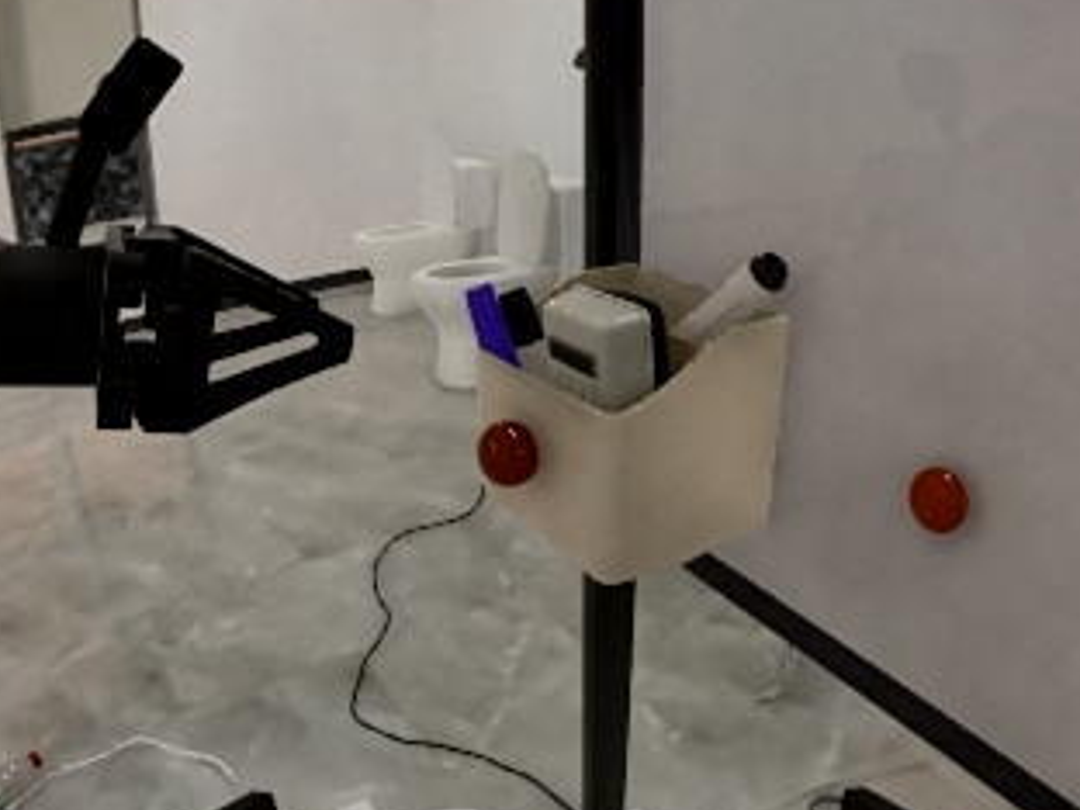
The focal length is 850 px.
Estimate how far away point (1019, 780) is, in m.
0.319
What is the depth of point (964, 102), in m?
0.256
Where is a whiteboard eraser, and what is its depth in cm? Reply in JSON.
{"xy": [607, 334], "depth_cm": 31.7}
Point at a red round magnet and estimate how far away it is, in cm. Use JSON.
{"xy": [500, 455], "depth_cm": 36.7}
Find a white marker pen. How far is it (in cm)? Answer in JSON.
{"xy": [763, 282], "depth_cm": 32.1}
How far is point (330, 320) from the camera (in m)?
0.316
